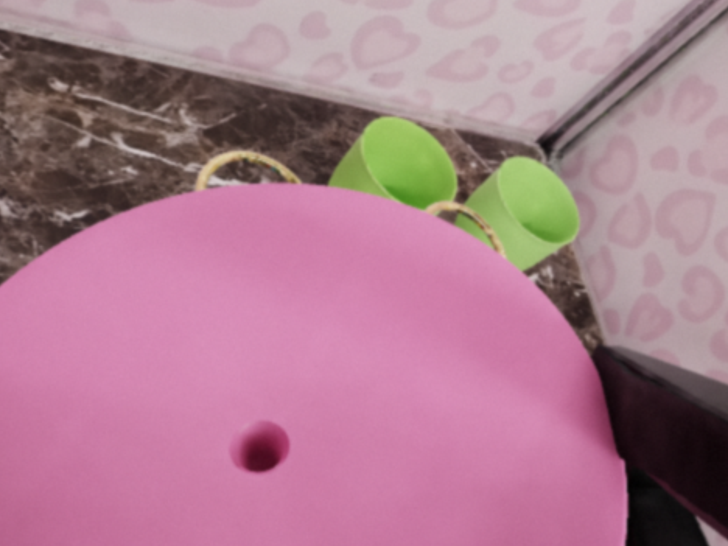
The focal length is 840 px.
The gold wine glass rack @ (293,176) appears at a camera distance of 35.0 centimetres.
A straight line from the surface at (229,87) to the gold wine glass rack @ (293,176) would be 46.5 centimetres long.
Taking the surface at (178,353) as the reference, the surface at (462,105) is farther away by 87.0 centimetres.
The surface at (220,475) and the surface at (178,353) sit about 1.6 centimetres from each other.
